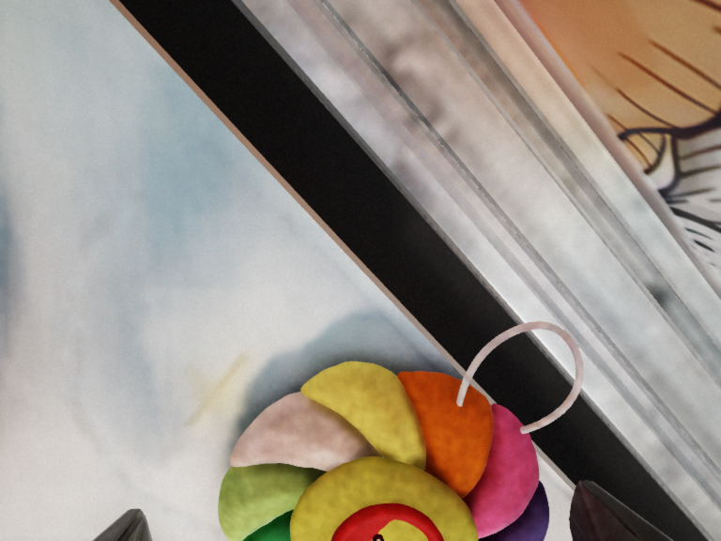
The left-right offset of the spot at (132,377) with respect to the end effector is 5.5 centimetres left.
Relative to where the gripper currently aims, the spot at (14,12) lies 6.9 centimetres left and 10.3 centimetres up.
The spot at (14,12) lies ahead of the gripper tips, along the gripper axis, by 3.4 centimetres.
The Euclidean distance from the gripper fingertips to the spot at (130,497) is 6.2 centimetres.
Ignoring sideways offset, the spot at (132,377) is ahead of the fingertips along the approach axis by 2.0 centimetres.
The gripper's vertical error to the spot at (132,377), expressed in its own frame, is 2.5 centimetres up.
